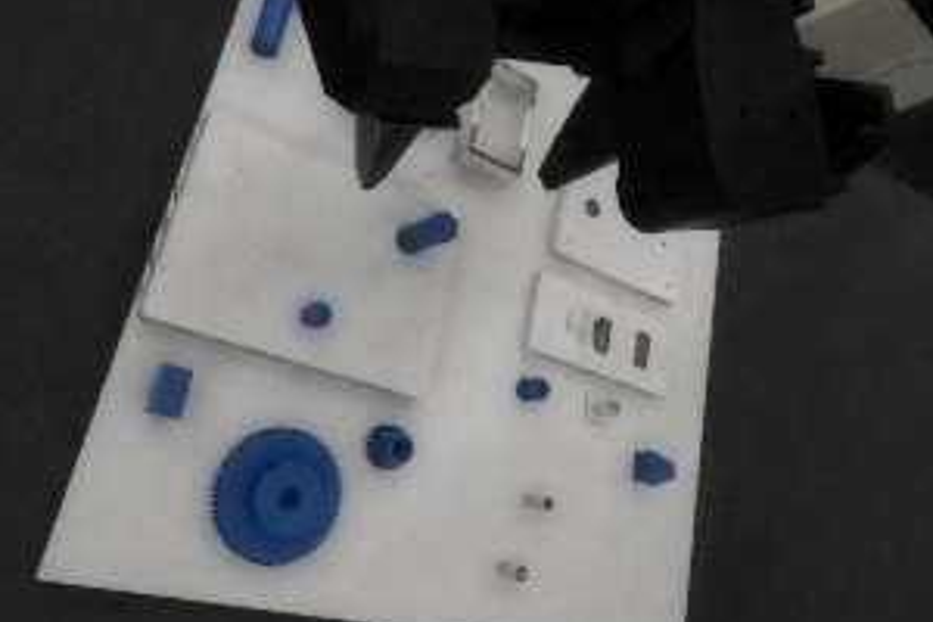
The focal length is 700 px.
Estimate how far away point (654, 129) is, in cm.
17.5
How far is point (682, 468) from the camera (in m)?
0.478
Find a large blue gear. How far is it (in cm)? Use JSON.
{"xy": [256, 489], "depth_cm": 31.3}
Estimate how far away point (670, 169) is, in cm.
17.2
